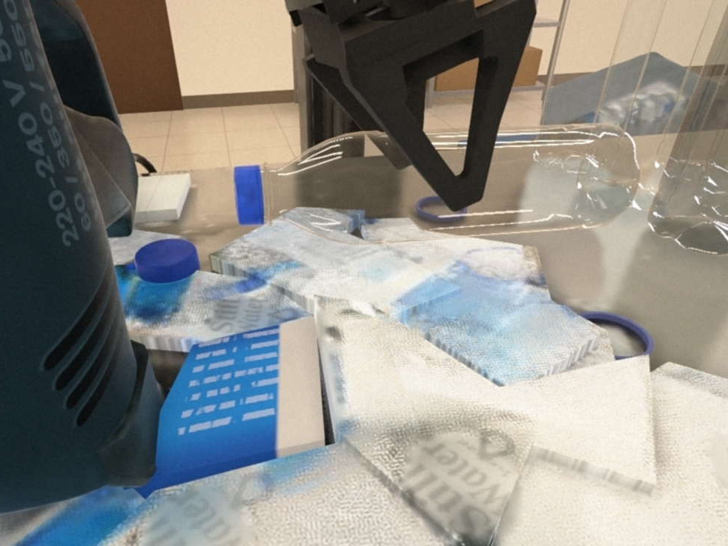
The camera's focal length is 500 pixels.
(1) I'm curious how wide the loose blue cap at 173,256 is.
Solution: 2.9 cm.
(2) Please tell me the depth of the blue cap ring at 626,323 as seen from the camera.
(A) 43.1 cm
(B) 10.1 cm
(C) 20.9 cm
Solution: C
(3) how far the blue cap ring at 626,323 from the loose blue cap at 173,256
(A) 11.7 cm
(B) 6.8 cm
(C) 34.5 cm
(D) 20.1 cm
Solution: D
